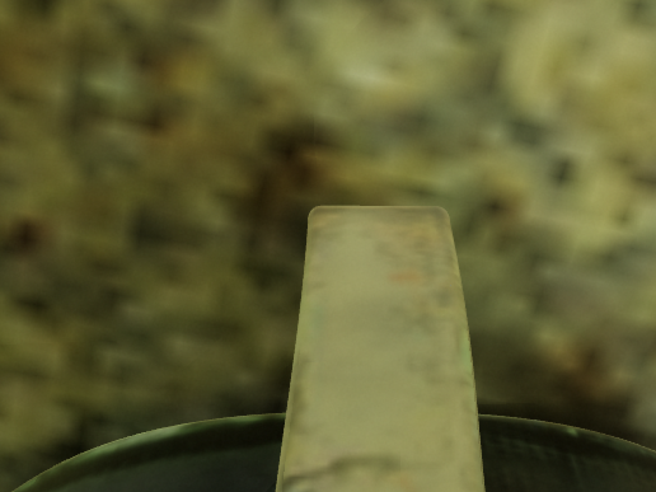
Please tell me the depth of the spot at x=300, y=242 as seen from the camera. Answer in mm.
287 mm
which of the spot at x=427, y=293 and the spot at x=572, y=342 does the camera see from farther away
the spot at x=572, y=342
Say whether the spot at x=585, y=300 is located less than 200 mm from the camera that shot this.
no
